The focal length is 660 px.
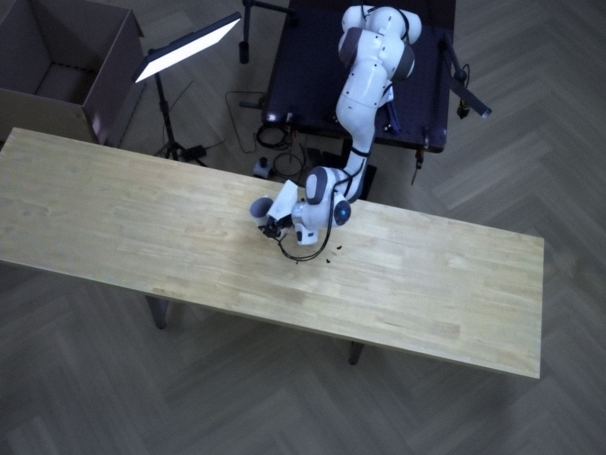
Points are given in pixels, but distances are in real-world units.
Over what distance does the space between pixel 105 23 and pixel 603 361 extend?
8.915 feet

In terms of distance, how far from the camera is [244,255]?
219.3 centimetres

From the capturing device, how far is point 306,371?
271.8cm

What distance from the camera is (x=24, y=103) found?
276.1 centimetres

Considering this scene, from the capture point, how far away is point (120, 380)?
2.655m

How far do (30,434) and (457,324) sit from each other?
166.1 centimetres

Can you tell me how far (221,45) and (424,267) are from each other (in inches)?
78.81

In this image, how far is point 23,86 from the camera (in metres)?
3.235

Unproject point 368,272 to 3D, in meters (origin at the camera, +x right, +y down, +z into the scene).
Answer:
(0.215, 0.149, 2.187)

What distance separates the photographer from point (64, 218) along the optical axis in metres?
2.224

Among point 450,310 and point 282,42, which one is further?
point 282,42

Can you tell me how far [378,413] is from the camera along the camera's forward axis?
2649 millimetres

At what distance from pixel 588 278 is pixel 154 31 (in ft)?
8.435

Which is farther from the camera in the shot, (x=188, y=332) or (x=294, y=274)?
(x=188, y=332)

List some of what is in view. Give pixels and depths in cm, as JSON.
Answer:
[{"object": "stop button", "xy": [266, 166], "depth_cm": 316.0}]

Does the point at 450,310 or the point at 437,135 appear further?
the point at 437,135

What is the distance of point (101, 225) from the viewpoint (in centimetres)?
221.8

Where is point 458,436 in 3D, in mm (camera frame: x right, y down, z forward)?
(616, 826, 2621)
